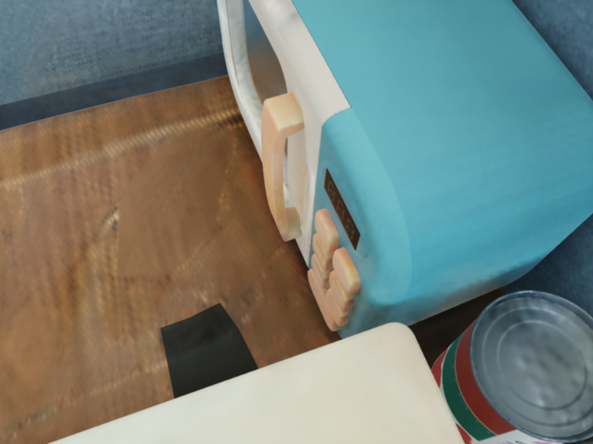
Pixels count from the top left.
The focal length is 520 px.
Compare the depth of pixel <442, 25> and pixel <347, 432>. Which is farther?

pixel <442, 25>

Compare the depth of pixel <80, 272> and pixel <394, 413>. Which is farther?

pixel <80, 272>

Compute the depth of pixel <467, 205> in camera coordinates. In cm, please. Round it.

approx. 19 cm

